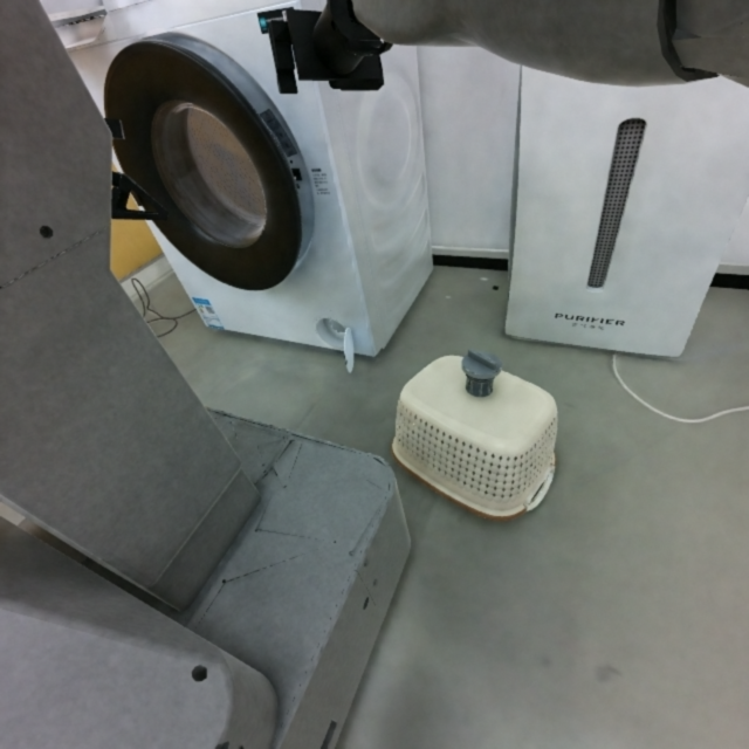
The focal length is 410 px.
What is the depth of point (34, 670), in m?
0.280
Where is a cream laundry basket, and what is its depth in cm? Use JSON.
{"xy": [517, 428], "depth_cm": 64.5}
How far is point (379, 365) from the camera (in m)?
1.063
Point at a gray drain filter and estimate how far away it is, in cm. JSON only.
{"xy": [479, 372], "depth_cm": 66.8}
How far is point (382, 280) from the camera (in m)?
1.006
